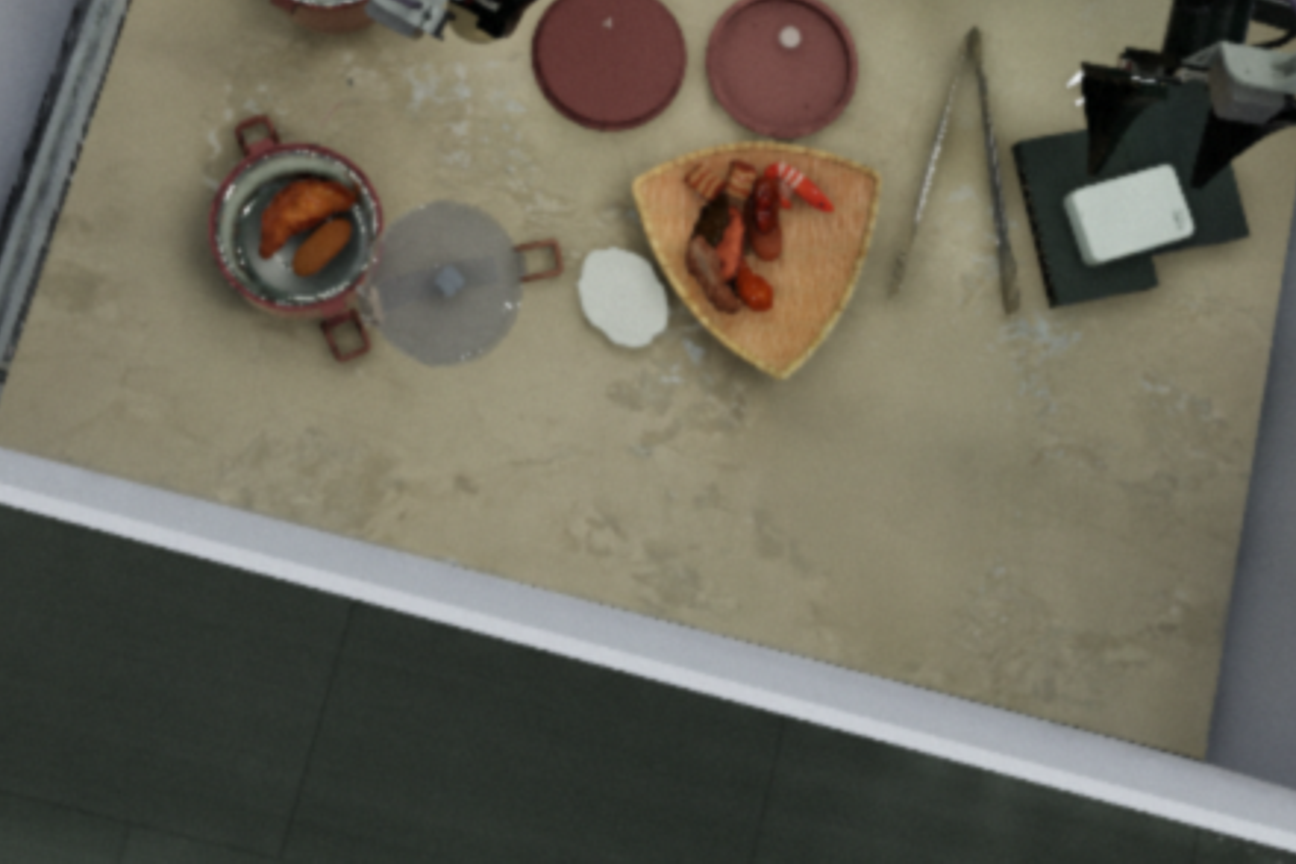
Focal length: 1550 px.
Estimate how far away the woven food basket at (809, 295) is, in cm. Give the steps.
True size: about 20.5 cm
Edges: (638, 210), (854, 282)
Apparent size = sqrt((854 - 638)^2 + (282 - 210)^2) = 228 px
Distance = focal length * true size / apparent size = 1550 * 20.5 / 228 = 139.4 cm
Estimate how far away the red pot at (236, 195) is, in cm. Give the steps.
True size: about 14.9 cm
Edges: (265, 310), (345, 156)
Apparent size = sqrt((345 - 265)^2 + (310 - 156)^2) = 174 px
Distance = focal length * true size / apparent size = 1550 * 14.9 / 174 = 132.7 cm
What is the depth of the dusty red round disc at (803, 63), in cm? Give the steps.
True size: about 14.4 cm
Edges: (706, 63), (858, 63)
Apparent size = 858 - 706 = 152 px
Distance = focal length * true size / apparent size = 1550 * 14.4 / 152 = 146.8 cm
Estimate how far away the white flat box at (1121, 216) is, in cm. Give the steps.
True size: about 10.8 cm
Edges: (1073, 231), (1183, 198)
Apparent size = sqrt((1183 - 1073)^2 + (231 - 198)^2) = 115 px
Distance = focal length * true size / apparent size = 1550 * 10.8 / 115 = 145.6 cm
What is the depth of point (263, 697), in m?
2.02
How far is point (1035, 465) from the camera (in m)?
1.42
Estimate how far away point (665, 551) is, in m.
1.36
